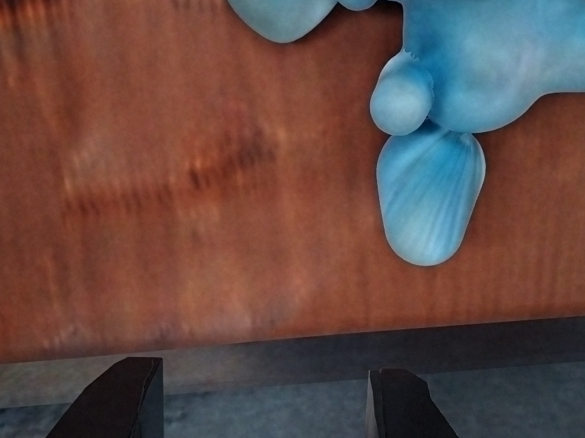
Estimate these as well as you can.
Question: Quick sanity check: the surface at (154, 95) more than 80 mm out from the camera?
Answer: Yes

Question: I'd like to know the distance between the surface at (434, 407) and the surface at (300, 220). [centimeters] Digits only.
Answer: 7.2

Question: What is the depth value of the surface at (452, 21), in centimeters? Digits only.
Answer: 15.7

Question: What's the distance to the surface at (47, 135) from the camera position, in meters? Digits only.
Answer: 0.193

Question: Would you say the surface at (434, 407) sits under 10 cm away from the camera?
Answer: No

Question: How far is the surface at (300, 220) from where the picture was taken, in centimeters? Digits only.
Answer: 20.4

